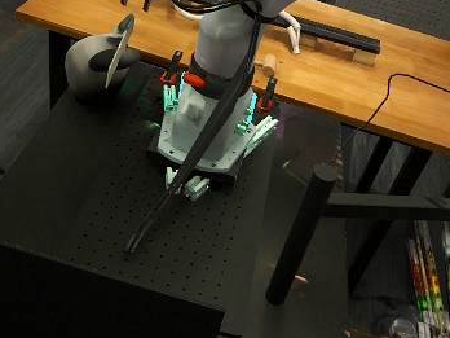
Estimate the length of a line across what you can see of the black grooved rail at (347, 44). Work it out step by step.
Actual span ≈ 22.7 cm
Edges: (300, 31), (378, 54)
Apparent span = √((378 − 300)² + (54 − 31)²) = 81 px
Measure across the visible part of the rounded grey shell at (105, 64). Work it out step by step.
Actual span ≈ 15.6 cm
Edges: (68, 85), (135, 49)
Apparent span = √((135 − 68)² + (85 − 49)²) = 76 px
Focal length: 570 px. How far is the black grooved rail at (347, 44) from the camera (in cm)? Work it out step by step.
Distance = focal length × actual span ÷ apparent span = 570 × 22.7 ÷ 81 = 159.7 cm
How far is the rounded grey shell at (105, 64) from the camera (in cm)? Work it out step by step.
Distance = focal length × actual span ÷ apparent span = 570 × 15.6 ÷ 76 = 117.0 cm
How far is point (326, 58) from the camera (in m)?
1.611
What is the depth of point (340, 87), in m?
1.515
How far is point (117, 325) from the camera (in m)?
0.628
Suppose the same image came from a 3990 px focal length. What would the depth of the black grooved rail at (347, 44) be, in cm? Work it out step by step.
Distance = focal length × actual span ÷ apparent span = 3990 × 22.7 ÷ 81 = 1118.2 cm
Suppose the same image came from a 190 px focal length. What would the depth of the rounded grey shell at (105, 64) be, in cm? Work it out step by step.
Distance = focal length × actual span ÷ apparent span = 190 × 15.6 ÷ 76 = 39.0 cm
